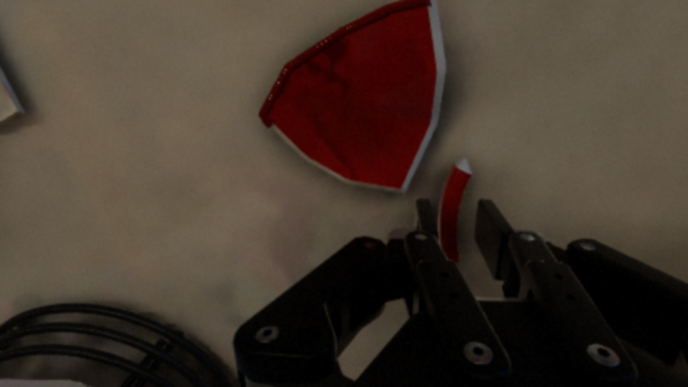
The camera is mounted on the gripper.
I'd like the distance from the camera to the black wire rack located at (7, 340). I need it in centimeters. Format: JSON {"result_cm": 22}
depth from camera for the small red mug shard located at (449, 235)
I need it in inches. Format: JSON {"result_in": 7}
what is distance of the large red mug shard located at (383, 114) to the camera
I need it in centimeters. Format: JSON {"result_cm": 16}
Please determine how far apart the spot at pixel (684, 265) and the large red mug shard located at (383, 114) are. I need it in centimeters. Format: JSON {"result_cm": 19}
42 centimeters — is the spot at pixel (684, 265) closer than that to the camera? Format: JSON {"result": true}
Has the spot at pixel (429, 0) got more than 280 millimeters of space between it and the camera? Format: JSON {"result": false}
